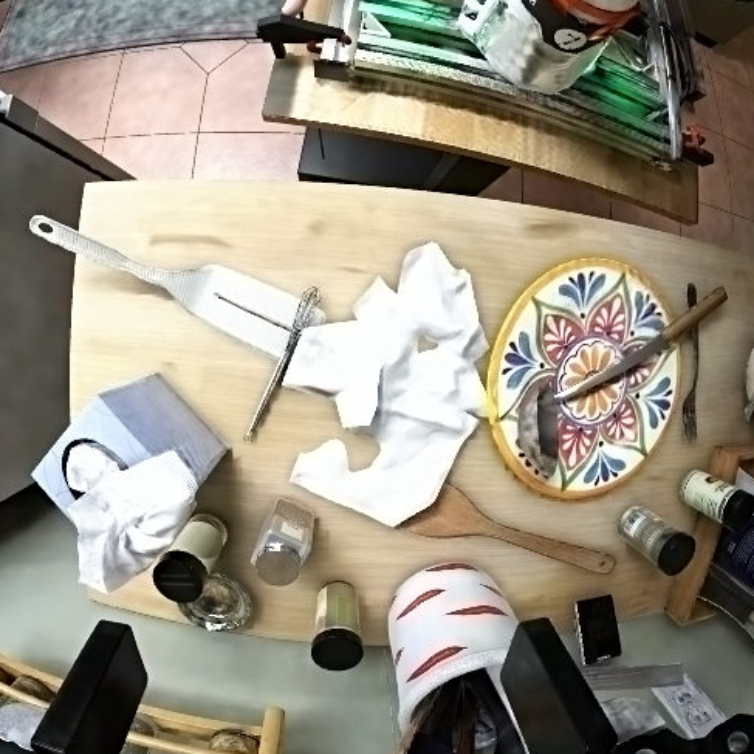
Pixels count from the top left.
Closer to the TCP: the point at (384,370) or the blue grey tissue box located at (132,516)?
The blue grey tissue box located at (132,516).
Which way should I jog the tool to line it up with the white crumpled sheet located at (407,384), left or right?
Right.
How far is the point at (284,677) from where the fingertips are?
About 44.6 cm.
Relative to the gripper, is the point at (472,736) on the left? (yes/no)
No.
How far forward is the white crumpled sheet located at (407,384), measured from the fingertips along where the gripper points?
About 34.4 cm.
how far till the fingertips are even with the point at (472,736)
About 14.2 cm.
Using the camera on my hand, how far up or down is the point at (472,736) from where I point?
33.8 cm down.
